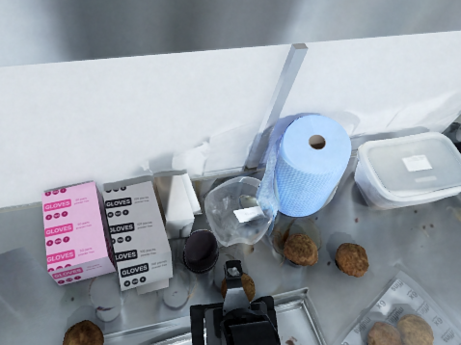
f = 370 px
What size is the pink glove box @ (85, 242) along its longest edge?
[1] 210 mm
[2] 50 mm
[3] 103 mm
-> 1
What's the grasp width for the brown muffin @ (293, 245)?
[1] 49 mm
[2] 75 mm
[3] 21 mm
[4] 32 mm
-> 2
